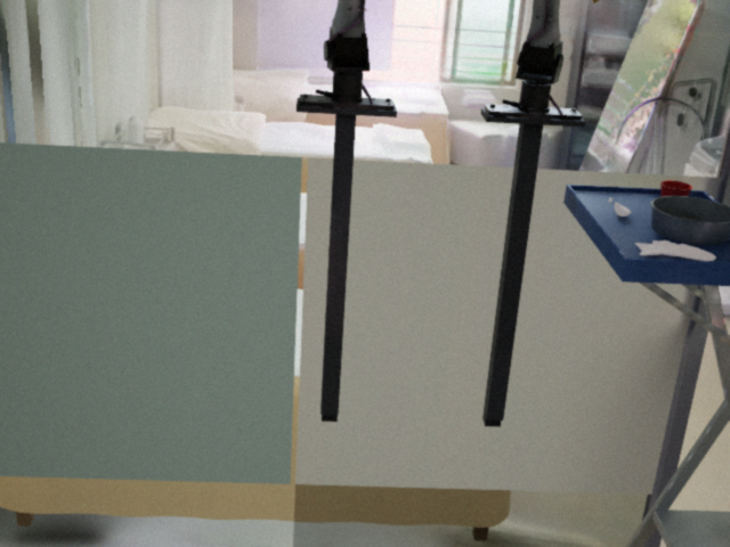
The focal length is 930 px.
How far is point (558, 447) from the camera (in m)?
2.814
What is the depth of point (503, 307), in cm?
215.1
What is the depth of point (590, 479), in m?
2.864
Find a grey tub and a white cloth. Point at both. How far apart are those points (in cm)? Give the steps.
Grey tub: pixel (672, 222), depth ≈ 192.4 cm
White cloth: pixel (690, 251), depth ≈ 185.3 cm
Difference in the image plane ≈ 6.2 cm
Depth difference = 192.4 - 185.3 = 7.1 cm
Straight-line distance = √(difference in the image plane² + depth difference²) = √(6.2² + 7.1²) = 9.4 cm
